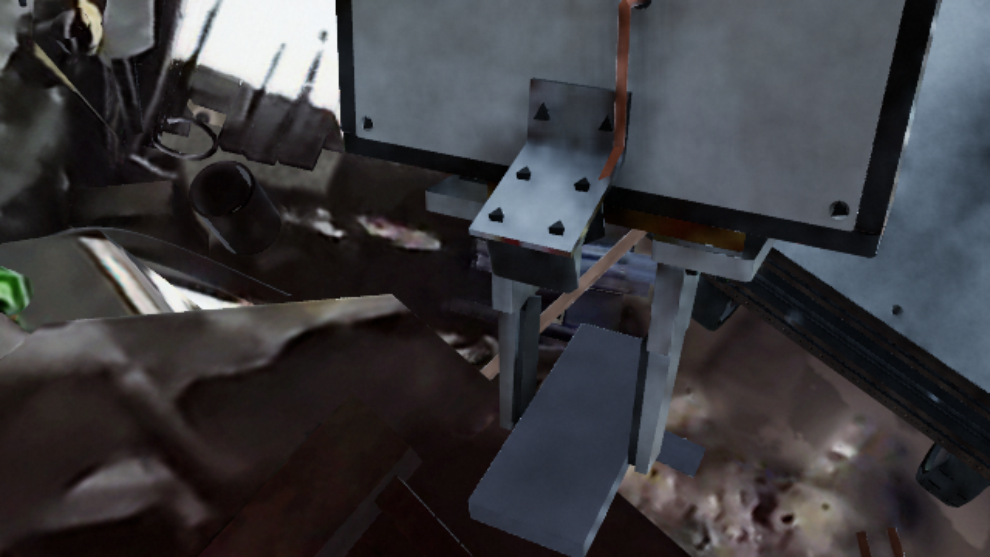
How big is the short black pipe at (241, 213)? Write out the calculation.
Actual size ≈ 13.6 cm
Edge pixels: (204, 168), (268, 246)
Size in pixels = √((268 − 204)² + (246 − 168)²) = 101 px
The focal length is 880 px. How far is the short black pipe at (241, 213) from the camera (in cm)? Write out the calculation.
Distance from the camera = focal length × actual size ÷ size in pixels = 880 × 13.6 ÷ 101 = 118.5 cm
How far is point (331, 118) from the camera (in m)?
1.20
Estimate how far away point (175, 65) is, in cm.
124.0
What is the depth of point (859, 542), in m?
1.00
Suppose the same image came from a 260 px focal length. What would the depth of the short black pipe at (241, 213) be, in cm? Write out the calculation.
Distance from the camera = focal length × actual size ÷ size in pixels = 260 × 13.6 ÷ 101 = 35.0 cm
